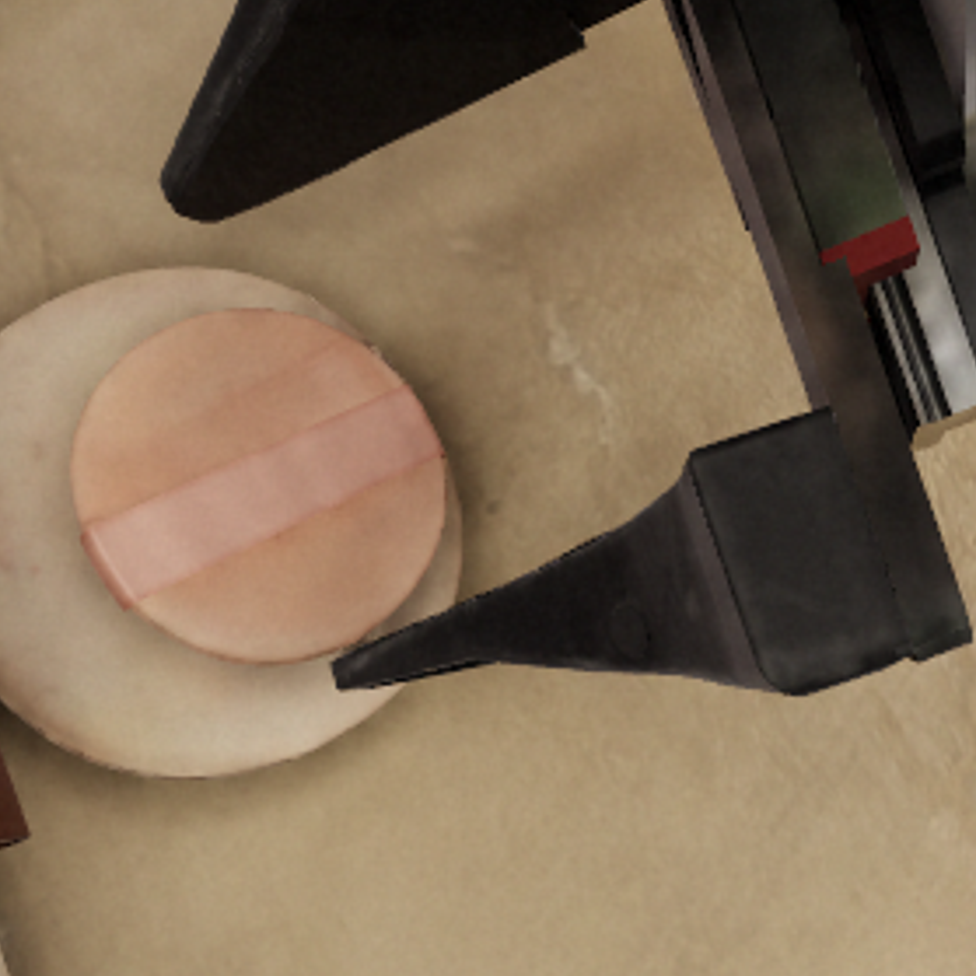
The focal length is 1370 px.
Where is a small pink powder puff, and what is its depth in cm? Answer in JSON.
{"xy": [323, 533], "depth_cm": 23.2}
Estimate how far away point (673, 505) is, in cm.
12.5
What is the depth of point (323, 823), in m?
0.249
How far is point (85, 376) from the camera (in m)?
0.230
